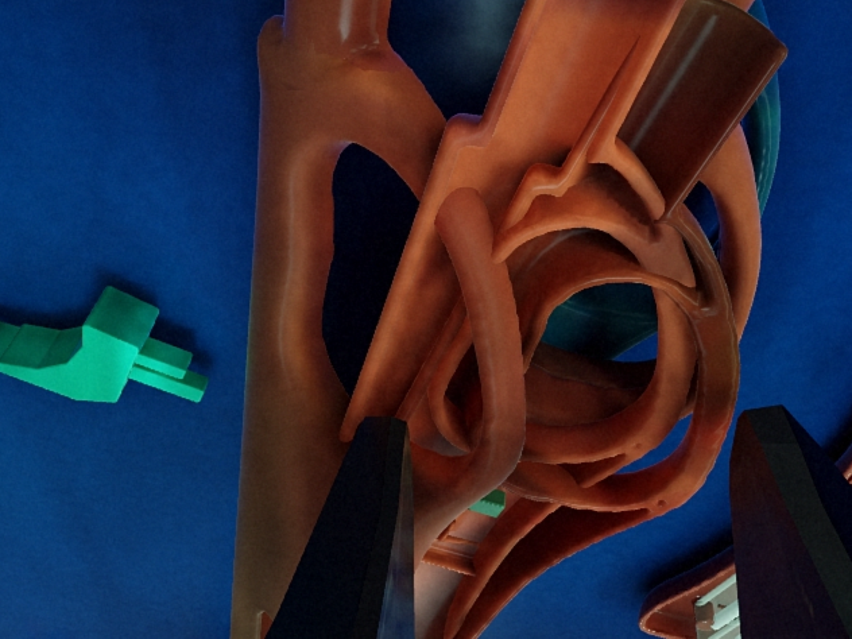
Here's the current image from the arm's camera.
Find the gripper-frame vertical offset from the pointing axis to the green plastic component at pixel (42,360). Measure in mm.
16 mm down
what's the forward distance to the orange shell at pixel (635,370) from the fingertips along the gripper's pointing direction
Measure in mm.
26 mm
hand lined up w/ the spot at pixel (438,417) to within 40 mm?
yes
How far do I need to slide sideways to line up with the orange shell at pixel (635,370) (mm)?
11 mm right
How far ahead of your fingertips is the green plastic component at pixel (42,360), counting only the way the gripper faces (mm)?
47 mm
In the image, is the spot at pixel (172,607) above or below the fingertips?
below
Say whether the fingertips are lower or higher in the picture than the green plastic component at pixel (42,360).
lower
